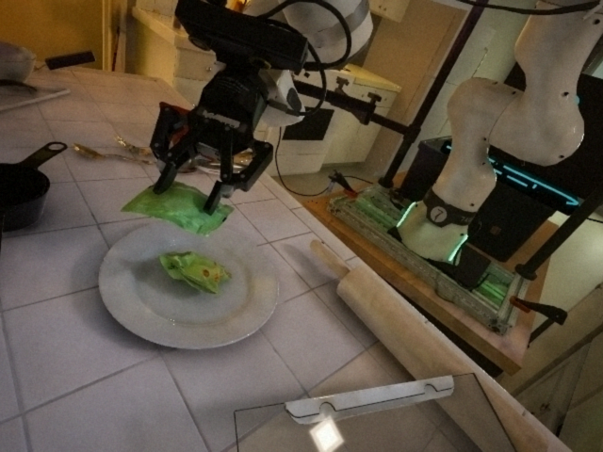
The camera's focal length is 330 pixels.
Along the viewing direction, how far away is the green sachet located at (190, 201)?
[A] 14 inches [B] 10 inches
A
Is it the spot at (49, 409) or the black handled utensil located at (53, 62) that's farther from the camera?
[A] the black handled utensil located at (53, 62) [B] the spot at (49, 409)
A
Of the spot at (70, 82) and the wooden rolling pin located at (374, 310), which one is farther from the camera?
[A] the spot at (70, 82) [B] the wooden rolling pin located at (374, 310)
A
Which one's nearer, the spot at (308, 273) or the spot at (155, 304)?
[A] the spot at (308, 273) [B] the spot at (155, 304)
B
Can you tell how far the spot at (23, 117) is from the camera?
[A] 24 inches [B] 41 inches
A
